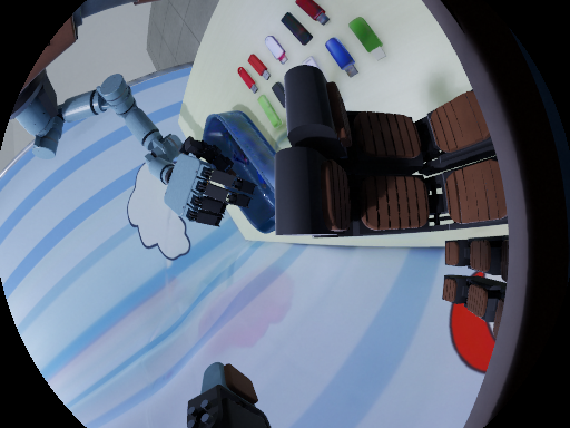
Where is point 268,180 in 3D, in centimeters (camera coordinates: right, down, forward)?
(-2.6, -5.4, 31.5)

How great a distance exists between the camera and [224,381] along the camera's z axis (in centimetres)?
6.1

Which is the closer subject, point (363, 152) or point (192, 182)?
point (363, 152)

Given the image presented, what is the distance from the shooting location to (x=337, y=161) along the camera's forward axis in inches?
2.54

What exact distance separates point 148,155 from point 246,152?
0.314 meters

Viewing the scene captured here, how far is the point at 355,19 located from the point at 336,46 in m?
0.041

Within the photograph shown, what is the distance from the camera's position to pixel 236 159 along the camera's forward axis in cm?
46.2

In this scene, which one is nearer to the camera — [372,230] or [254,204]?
[372,230]

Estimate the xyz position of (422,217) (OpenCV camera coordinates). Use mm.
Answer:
(46, 1, 56)

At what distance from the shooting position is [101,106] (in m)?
0.337

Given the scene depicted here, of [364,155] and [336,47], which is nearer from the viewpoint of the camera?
[364,155]

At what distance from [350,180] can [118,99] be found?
615mm

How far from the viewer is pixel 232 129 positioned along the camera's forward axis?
307 mm

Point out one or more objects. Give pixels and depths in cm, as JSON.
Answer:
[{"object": "dark red usb flash drive", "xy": [317, 16], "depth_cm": 14.8}, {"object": "blue usb flash drive", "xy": [342, 54], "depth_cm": 16.7}]

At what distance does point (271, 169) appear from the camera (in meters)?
0.326

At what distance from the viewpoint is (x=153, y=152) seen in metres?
0.433

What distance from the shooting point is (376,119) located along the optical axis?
0.198 ft

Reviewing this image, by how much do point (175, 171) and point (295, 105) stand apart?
38.3 centimetres
